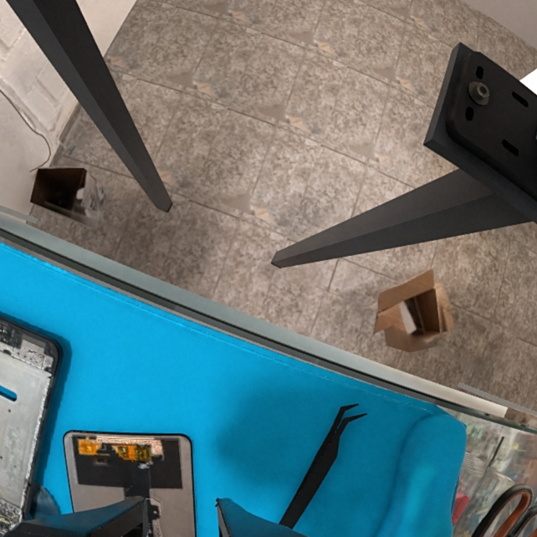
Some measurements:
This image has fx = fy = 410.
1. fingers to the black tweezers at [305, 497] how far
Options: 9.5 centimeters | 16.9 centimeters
9.5 centimeters
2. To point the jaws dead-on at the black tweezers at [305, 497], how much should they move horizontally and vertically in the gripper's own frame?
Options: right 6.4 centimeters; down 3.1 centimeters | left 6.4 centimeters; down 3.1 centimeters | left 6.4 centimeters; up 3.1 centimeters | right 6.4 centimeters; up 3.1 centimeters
right 6.4 centimeters; down 3.1 centimeters
